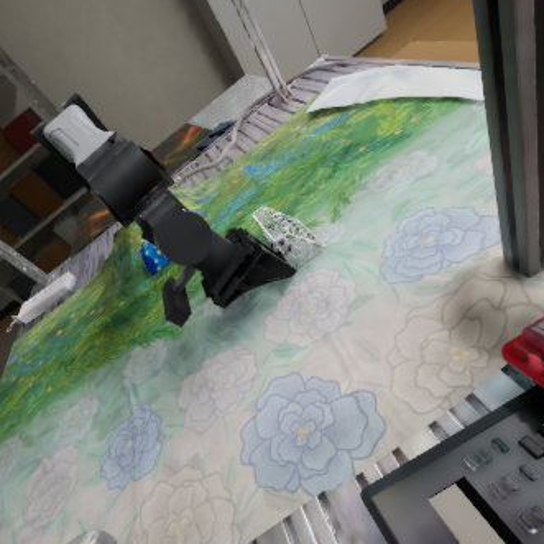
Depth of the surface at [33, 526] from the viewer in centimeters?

43.9

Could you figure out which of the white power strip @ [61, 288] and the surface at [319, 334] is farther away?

white power strip @ [61, 288]

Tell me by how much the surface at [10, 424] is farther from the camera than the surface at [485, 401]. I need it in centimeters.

36.4

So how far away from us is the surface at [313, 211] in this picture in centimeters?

63.1

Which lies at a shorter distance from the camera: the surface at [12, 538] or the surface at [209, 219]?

surface at [12, 538]

